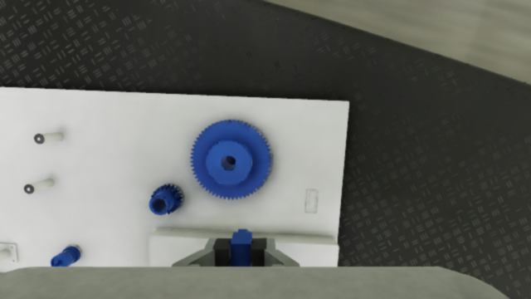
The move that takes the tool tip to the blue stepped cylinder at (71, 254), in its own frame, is 5.8 in to the left, 1.2 in down and 1.9 in forward.
